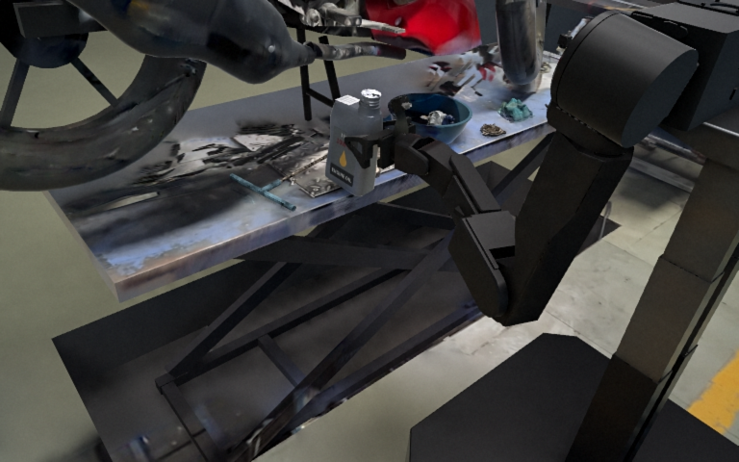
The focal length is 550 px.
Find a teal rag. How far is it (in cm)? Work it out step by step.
Location: (515, 114)
Edges: (502, 103), (529, 116)
Size in the image = √((529 − 502)² + (116 − 103)²) = 30 px
True size ≈ 8.9 cm
Distance = focal length × true size ÷ size in the image = 550 × 8.9 ÷ 30 = 163.2 cm
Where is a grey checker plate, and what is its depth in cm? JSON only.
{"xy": [316, 183], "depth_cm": 124.6}
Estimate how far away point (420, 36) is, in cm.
131.1
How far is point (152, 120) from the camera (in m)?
1.088
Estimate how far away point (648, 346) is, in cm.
87.0
